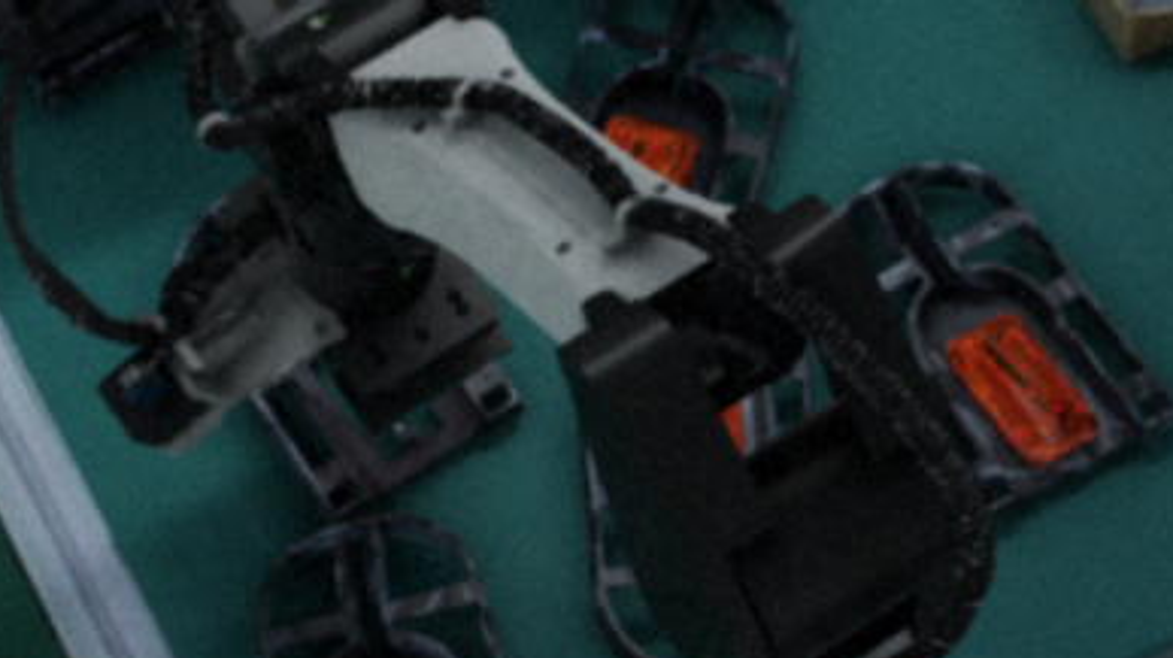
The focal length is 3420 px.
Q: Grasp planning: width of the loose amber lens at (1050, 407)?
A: Approximately 0.04 m
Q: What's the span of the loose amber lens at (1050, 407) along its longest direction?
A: Approximately 0.07 m
